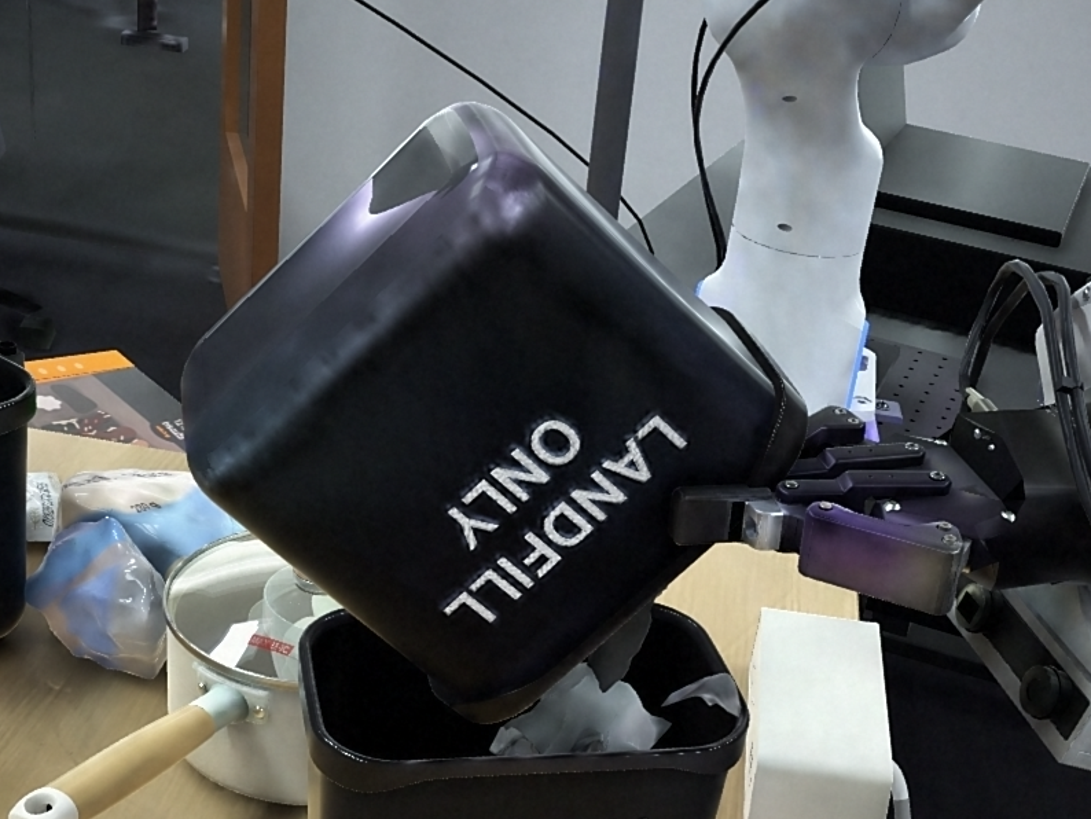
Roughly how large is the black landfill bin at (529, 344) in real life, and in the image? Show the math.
Actual size ≈ 18.9 cm
Opposite edges: (303, 238), (658, 593)
Size in the image = √((658 - 303)² + (593 - 238)²) = 502 px
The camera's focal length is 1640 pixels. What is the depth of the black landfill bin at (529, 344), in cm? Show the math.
Depth = focal length · actual size / size in the image = 1640 · 18.9 / 502 = 61.7 cm
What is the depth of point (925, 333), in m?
1.76
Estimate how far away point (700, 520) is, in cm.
61.8
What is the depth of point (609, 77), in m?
1.44
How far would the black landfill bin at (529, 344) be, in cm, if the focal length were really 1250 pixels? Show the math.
Depth = focal length · actual size / size in the image = 1250 · 18.9 / 502 = 47.1 cm
